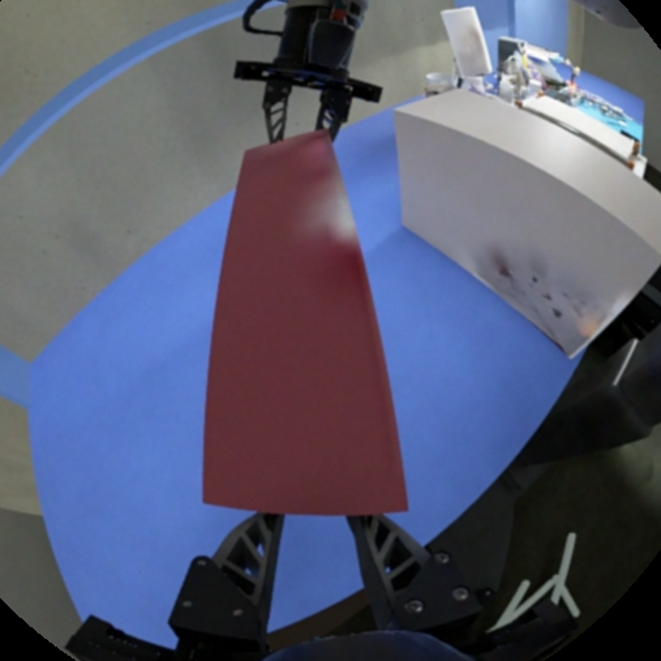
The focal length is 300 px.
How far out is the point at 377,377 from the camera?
0.127 m

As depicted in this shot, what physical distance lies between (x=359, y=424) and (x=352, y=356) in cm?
3.1

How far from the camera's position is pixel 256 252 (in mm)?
175

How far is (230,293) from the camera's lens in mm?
164

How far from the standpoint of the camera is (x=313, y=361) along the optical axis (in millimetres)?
136

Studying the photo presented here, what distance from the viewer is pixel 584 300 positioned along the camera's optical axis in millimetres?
207

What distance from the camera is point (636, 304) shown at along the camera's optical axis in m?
0.554

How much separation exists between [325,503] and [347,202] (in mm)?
171

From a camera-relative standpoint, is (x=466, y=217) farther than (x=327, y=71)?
Yes

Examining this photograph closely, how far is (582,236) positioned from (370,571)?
0.266 m

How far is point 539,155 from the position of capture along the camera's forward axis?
176 mm

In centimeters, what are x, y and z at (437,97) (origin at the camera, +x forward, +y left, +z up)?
(25.3, -13.2, 26.6)

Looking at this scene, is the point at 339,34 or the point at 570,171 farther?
the point at 570,171

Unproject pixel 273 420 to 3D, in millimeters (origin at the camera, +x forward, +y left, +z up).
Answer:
(126, 25, -40)

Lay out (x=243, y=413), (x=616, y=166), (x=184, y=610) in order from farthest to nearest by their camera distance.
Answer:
1. (x=616, y=166)
2. (x=243, y=413)
3. (x=184, y=610)

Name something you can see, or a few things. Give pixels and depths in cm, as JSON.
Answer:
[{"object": "paper towel roll", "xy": [467, 58], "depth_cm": 35.4}, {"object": "white box", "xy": [480, 201], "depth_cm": 25.2}, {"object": "red box", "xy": [291, 202], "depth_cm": 19.2}]

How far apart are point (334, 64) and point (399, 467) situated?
0.853 feet

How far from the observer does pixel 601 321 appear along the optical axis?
0.653 ft
